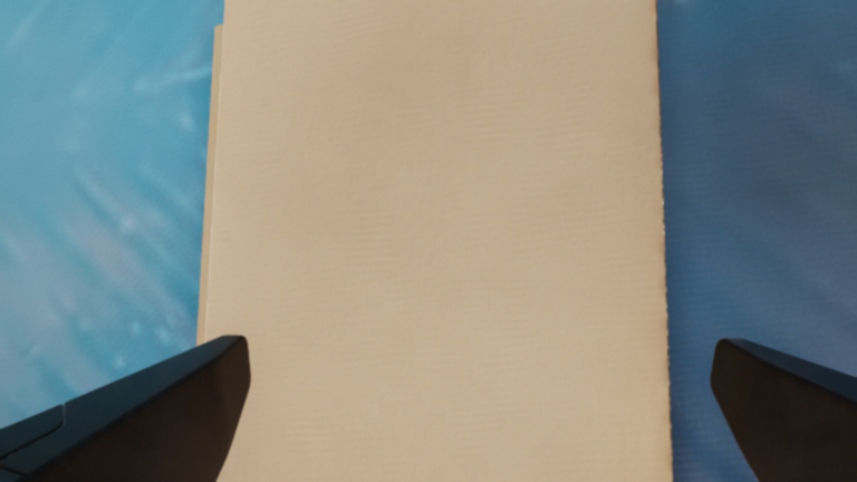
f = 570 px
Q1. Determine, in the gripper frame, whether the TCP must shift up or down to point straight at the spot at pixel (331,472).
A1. down

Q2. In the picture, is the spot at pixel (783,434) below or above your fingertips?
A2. below

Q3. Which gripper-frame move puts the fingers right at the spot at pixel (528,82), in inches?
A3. right 0.5 in, up 2.0 in and forward 1.8 in

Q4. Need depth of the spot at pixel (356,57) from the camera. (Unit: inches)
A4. approximately 5.7 in

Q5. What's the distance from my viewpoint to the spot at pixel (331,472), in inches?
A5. approximately 5.3 in

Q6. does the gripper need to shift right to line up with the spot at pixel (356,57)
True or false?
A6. false

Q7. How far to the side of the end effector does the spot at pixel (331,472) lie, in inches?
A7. left 1.3 in

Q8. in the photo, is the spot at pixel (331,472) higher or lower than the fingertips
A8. lower

